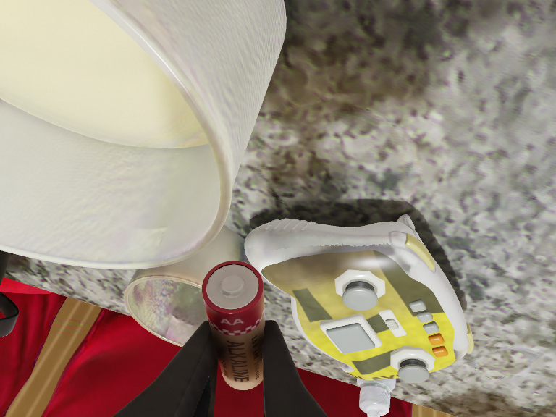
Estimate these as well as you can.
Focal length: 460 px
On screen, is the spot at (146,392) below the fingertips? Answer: Yes.
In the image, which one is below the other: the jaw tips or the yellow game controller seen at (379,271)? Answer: In the image, the jaw tips are below the yellow game controller seen at (379,271).
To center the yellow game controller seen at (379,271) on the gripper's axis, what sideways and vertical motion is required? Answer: It's 63mm right and 53mm down in the gripper's frame.
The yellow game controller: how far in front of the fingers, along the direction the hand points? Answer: About 99mm.
